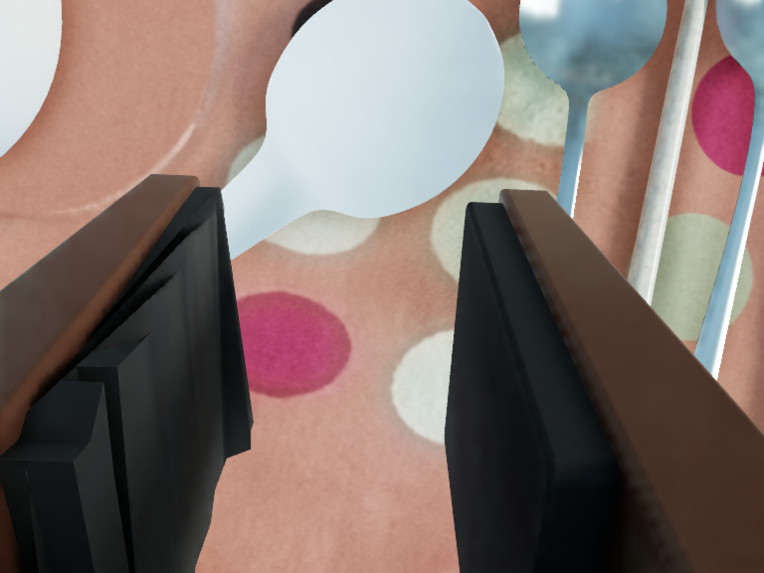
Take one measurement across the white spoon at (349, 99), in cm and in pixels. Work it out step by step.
Actual size: about 5.6 cm
Endpoints: (323, 7), (383, 216)
Apparent size = sqrt((383 - 323)^2 + (216 - 7)^2) = 217 px
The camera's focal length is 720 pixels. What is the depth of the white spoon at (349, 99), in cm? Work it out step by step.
Distance from the camera = focal length * actual size / apparent size = 720 * 5.6 / 217 = 18.6 cm
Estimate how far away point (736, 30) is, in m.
0.195
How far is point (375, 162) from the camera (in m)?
0.196
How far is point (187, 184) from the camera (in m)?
0.060
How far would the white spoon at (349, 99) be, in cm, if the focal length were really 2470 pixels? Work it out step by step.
Distance from the camera = focal length * actual size / apparent size = 2470 * 5.6 / 217 = 63.7 cm
